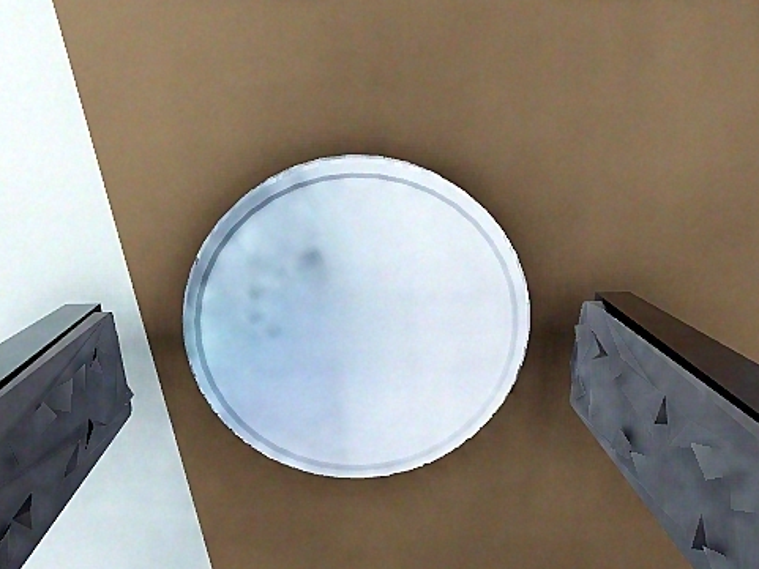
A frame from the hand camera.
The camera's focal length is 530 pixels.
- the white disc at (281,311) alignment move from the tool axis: left 10 mm, up 4 mm
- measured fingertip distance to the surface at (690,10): 62 mm
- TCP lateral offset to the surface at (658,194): right 44 mm
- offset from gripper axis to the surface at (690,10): right 44 mm, up 42 mm
